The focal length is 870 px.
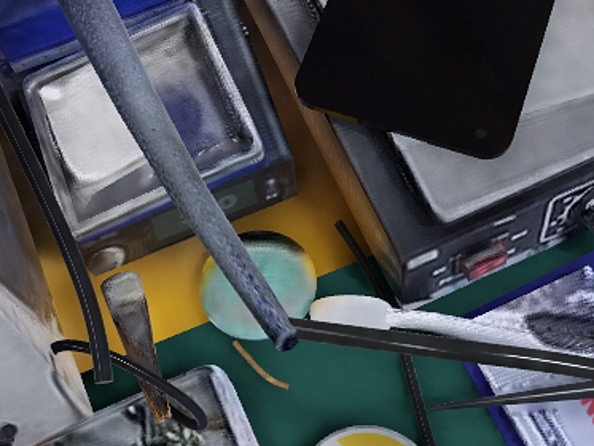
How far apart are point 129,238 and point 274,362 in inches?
2.69

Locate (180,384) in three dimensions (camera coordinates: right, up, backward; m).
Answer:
(-0.041, -0.057, -0.307)

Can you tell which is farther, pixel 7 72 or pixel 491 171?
pixel 7 72

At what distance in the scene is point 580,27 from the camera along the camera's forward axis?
0.299 m

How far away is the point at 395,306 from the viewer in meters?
0.317

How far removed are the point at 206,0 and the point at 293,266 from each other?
0.352 feet

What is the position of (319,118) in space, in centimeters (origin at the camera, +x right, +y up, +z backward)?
(0.8, 3.8, -31.7)

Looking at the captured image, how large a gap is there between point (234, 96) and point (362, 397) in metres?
0.113

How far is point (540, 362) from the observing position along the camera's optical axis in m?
0.143

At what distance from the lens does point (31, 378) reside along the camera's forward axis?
0.250m

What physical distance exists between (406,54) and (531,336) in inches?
4.09

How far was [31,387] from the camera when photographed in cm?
25.3

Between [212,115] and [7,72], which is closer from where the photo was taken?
[212,115]

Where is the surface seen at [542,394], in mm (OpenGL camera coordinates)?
(80, -56, -282)

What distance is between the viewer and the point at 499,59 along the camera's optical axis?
11.53 inches

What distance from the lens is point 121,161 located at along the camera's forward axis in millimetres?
278

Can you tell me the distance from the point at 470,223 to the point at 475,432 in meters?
0.073

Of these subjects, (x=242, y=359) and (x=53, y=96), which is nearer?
(x=53, y=96)

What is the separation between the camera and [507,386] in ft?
0.969

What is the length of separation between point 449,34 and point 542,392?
0.124m

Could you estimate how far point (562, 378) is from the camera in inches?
11.62
